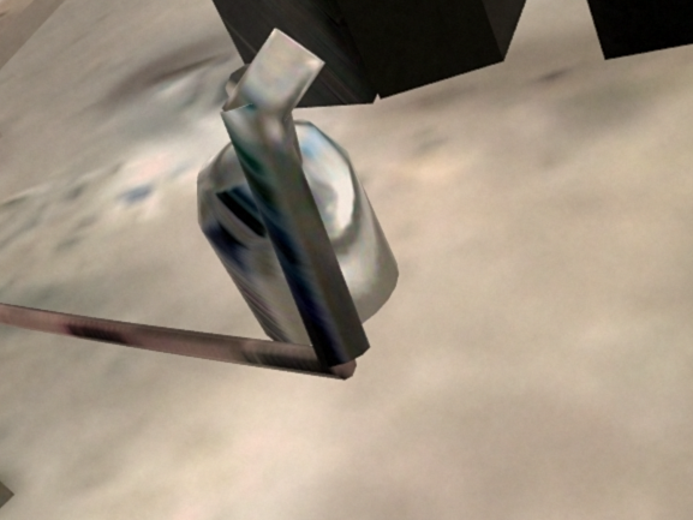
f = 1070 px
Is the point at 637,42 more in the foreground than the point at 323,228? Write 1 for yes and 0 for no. 0
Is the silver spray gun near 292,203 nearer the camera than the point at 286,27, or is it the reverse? silver spray gun near 292,203
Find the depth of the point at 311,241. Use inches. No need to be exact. 23
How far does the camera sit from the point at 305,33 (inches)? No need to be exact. 35
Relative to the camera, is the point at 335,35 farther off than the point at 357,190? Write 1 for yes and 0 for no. 1
